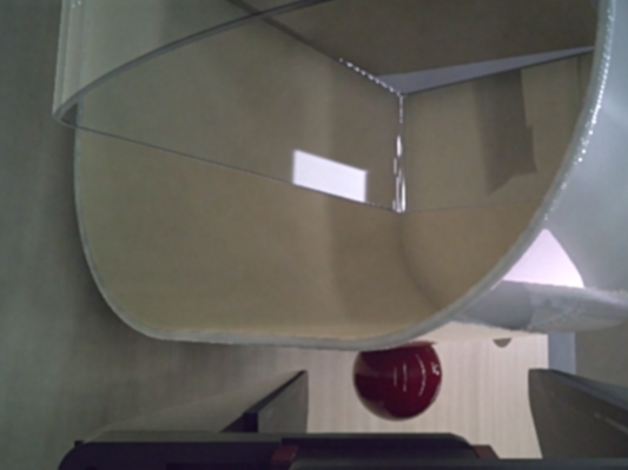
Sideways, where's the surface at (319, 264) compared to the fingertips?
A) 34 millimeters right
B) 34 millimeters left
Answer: B
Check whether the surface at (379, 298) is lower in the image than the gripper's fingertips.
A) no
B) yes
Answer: A
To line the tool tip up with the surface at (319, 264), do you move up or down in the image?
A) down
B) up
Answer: B
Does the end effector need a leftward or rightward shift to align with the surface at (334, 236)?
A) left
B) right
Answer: A
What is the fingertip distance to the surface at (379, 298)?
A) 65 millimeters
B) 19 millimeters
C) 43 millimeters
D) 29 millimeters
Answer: A
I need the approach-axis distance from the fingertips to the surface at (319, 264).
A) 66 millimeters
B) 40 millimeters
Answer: B
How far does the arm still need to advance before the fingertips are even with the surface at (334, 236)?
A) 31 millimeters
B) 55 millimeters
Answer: B
